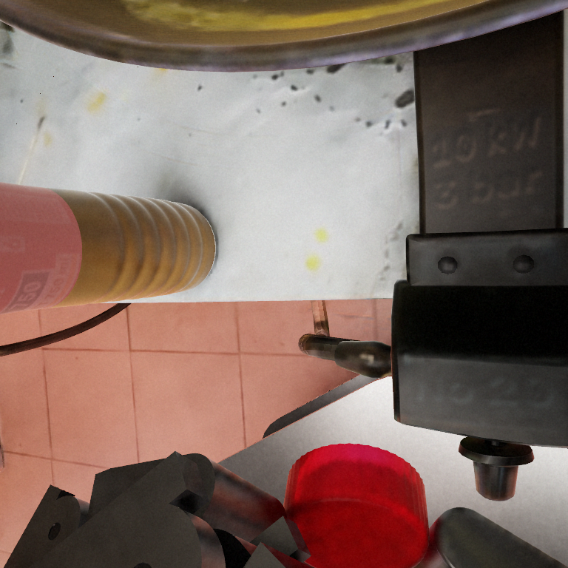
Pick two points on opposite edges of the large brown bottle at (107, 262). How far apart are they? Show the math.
Physical size: about 7.0 cm
Edge pixels: (107, 193), (107, 301)
Apparent size = 301 - 193 = 108 px
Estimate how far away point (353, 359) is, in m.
0.32
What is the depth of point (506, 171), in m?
0.26
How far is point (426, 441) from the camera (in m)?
0.51
